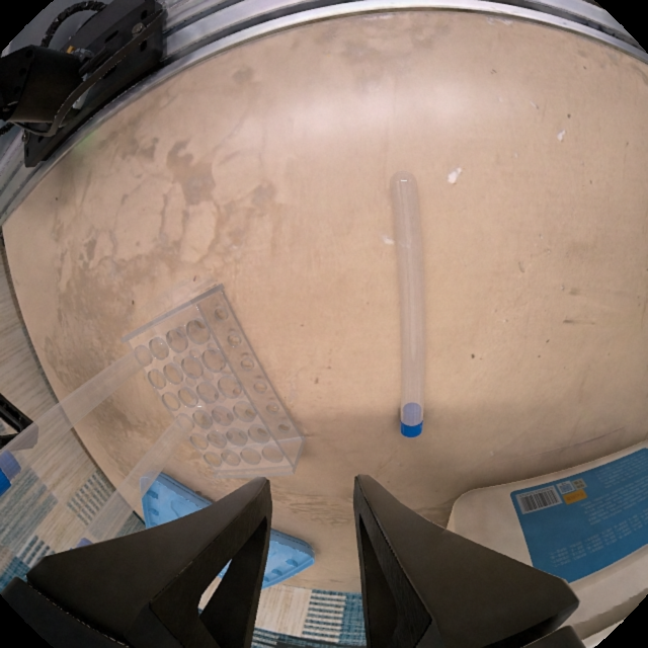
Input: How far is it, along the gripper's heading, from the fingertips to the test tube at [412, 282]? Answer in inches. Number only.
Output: 2.5
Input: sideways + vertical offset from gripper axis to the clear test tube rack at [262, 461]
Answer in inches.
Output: left 1.5, down 2.0
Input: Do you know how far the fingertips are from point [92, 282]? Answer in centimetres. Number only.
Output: 24.7
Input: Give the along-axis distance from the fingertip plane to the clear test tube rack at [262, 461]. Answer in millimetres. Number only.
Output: 94
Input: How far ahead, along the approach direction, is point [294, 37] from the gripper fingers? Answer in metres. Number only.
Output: 0.050
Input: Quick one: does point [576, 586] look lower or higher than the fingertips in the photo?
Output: lower
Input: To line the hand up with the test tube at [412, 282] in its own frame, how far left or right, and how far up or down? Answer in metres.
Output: right 0.049, up 0.070
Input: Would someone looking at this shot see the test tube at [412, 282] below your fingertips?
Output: no
